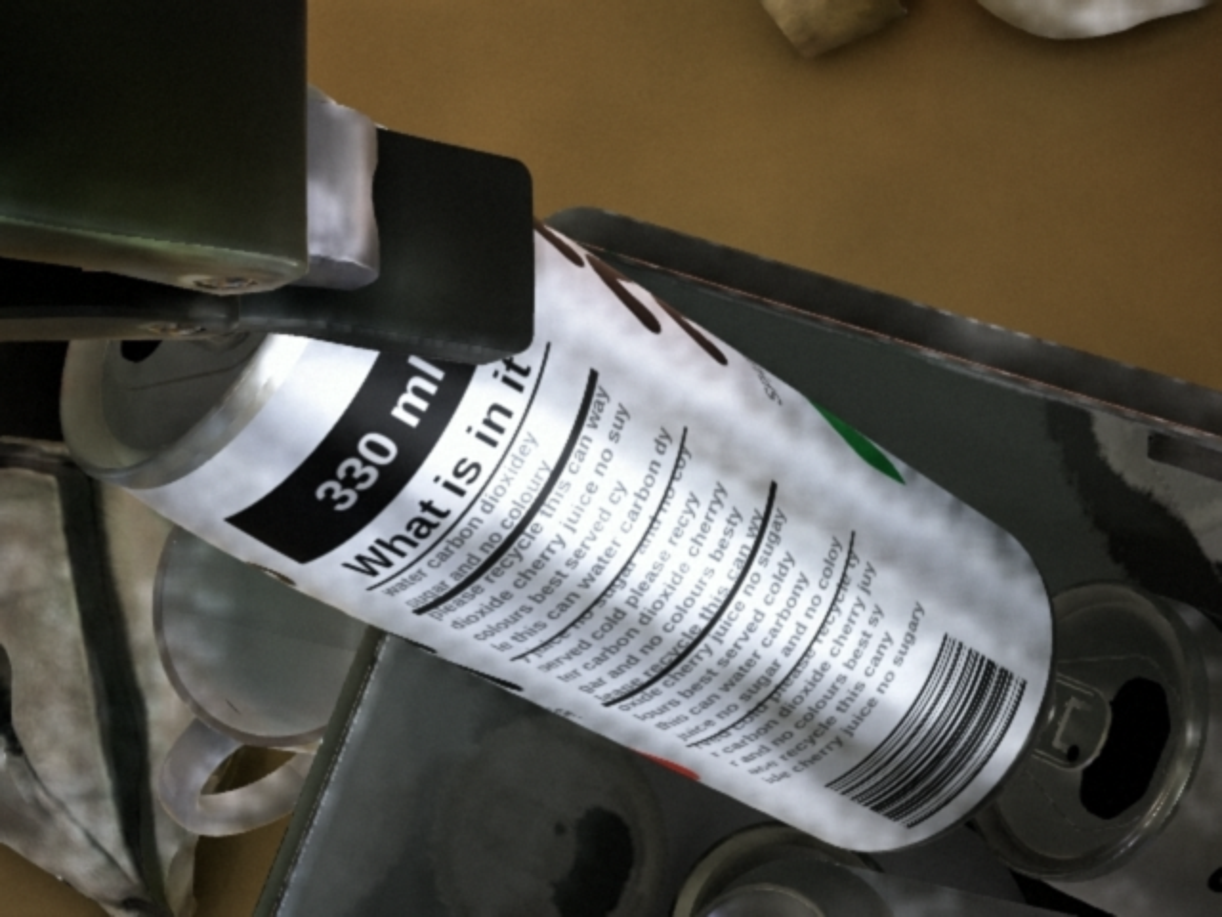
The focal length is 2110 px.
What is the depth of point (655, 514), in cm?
26.6
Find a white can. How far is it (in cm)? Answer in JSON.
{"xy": [829, 684], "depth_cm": 29.1}
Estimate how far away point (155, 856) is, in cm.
68.6
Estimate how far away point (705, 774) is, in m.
0.31
